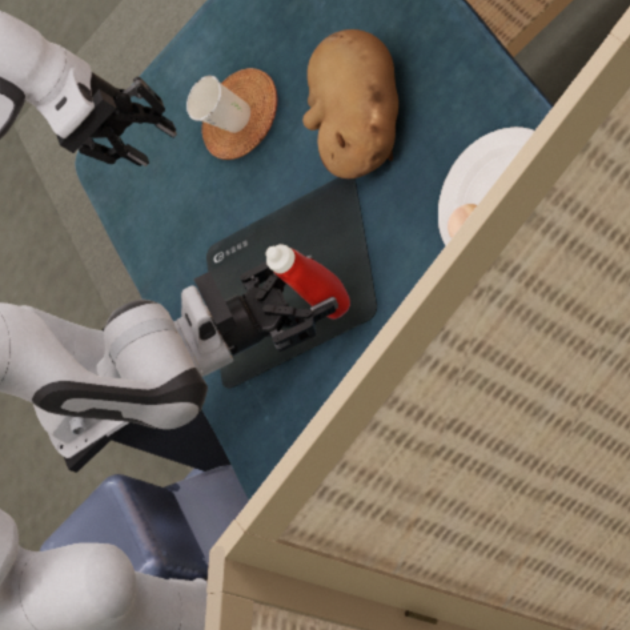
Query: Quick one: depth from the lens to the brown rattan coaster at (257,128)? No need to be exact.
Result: 2.8 meters from the camera.
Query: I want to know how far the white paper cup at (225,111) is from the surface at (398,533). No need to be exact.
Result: I get 1.5 meters.
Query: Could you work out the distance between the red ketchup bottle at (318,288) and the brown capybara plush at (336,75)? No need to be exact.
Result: The distance is about 0.3 meters.
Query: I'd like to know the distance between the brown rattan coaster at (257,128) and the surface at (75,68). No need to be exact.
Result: Roughly 0.5 meters in a straight line.
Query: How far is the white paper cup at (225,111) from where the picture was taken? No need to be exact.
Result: That's 2.8 meters.
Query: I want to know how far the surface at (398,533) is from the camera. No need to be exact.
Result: That's 1.4 meters.
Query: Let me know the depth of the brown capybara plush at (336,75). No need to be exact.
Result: The camera is 2.6 meters from the brown capybara plush at (336,75).
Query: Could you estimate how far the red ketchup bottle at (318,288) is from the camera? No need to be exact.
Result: Roughly 2.5 meters.
